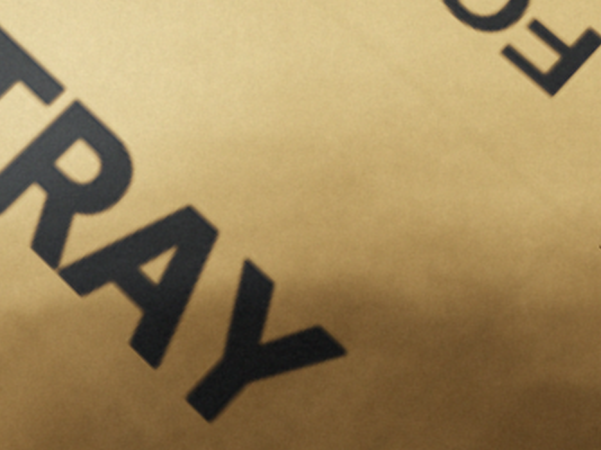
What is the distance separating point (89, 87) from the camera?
0.096 meters

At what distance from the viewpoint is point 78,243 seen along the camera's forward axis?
0.093 m

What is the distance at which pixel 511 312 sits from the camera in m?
0.095

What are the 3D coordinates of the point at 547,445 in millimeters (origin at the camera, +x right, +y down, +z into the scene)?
(21, 18, 93)

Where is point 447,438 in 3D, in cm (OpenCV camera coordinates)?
(1.2, 1.8, 9.2)

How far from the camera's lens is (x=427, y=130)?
0.097 meters

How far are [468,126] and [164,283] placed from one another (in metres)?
0.031

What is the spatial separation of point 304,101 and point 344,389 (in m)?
0.026

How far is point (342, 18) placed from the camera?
0.325ft

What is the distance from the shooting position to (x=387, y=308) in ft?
0.308

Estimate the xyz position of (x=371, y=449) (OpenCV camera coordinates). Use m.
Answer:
(0.006, 0.019, 0.092)

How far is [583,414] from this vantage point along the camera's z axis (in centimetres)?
9.3

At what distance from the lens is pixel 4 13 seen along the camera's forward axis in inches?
3.83

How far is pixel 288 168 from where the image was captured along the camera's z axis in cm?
9.6

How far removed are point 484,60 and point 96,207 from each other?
3.8 cm
